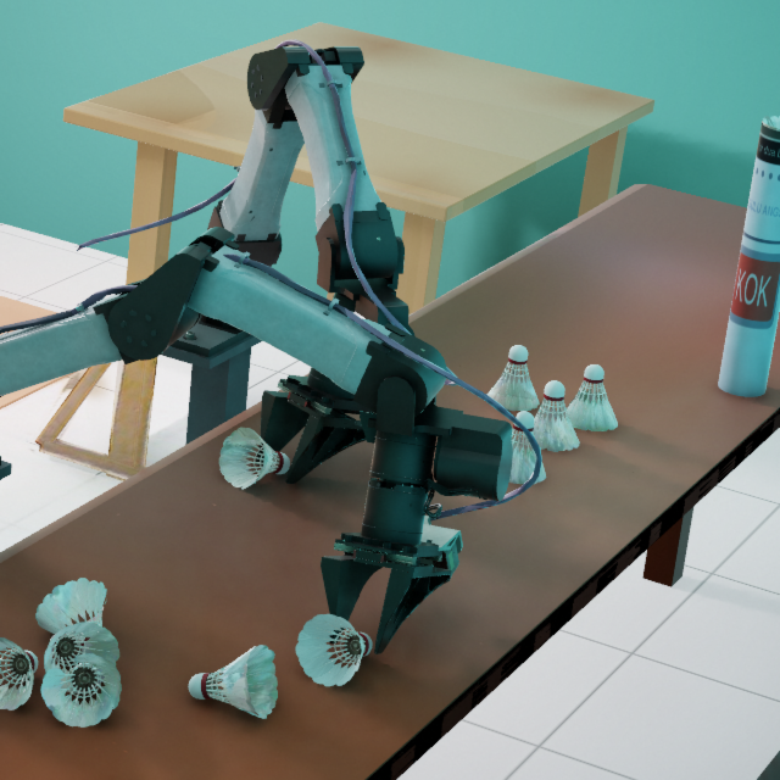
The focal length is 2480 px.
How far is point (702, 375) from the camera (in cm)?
309.0
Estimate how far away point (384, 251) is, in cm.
262.7
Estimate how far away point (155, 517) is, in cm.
254.4
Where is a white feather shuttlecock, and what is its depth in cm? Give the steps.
Location: (317, 635)
Edges: (301, 630), (357, 670)
Size in the image = √((357 - 301)² + (670 - 630)²) = 69 px
Actual size ≈ 6.3 cm
Distance from the camera = focal length · actual size / size in the image = 2480 · 6.3 / 69 = 226.4 cm
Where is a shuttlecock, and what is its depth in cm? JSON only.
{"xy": [250, 677], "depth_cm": 221.0}
